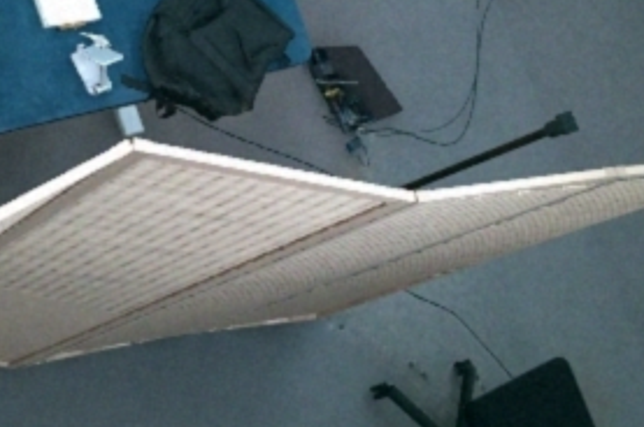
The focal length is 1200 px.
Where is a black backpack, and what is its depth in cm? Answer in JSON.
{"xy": [233, 45], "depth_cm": 308.0}
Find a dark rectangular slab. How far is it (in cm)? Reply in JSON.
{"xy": [345, 61], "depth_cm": 423.6}
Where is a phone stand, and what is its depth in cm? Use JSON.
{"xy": [98, 59], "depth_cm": 277.2}
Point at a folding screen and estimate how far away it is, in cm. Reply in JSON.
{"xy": [173, 268], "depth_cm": 231.7}
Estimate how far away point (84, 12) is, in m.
2.881
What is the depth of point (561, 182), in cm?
209.3
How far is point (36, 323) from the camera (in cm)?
278.5
